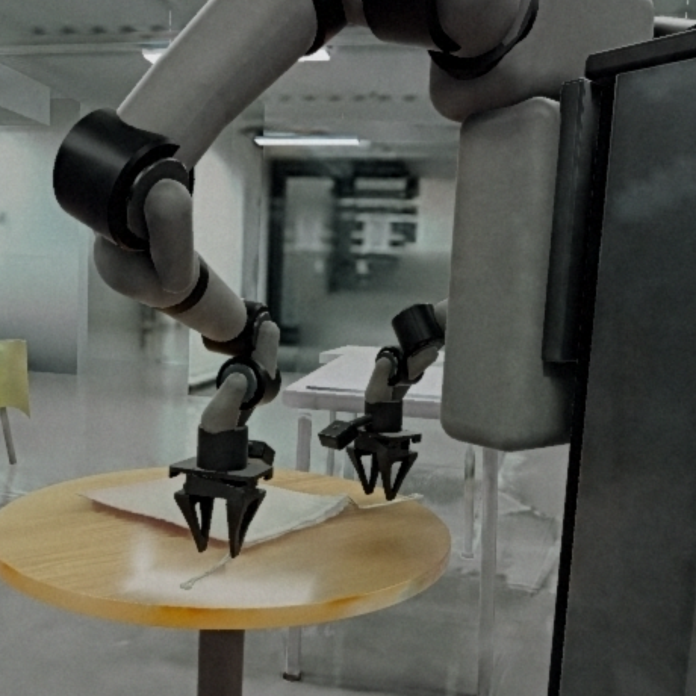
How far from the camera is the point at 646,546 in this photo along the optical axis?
56.8 centimetres

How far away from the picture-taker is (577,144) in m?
0.60

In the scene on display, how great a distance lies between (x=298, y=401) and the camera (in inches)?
75.05

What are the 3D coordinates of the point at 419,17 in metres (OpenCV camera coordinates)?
(0.051, -0.236, 0.558)

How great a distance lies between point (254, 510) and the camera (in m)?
0.84

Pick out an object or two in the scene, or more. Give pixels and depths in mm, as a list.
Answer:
- white table (486, 598): 1899 mm
- cream cloth drawstring bag (268, 519): 996 mm
- white slab (342, 379): 2165 mm

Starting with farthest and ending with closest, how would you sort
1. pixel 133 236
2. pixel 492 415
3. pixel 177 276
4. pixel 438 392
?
pixel 438 392 → pixel 492 415 → pixel 177 276 → pixel 133 236

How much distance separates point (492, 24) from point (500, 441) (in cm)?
32.1

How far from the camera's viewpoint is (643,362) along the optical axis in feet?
1.87

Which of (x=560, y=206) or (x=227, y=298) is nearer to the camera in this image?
(x=560, y=206)

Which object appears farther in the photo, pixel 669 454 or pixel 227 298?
pixel 227 298

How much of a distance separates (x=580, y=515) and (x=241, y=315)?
0.37 m

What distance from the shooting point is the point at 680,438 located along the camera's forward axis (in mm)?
550

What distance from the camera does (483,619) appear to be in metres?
1.90

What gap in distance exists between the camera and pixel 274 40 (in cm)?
57.3

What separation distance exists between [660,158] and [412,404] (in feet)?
4.39

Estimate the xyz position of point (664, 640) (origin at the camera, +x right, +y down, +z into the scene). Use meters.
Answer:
(0.231, 0.214, 0.557)

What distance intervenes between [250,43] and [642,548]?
18.58 inches
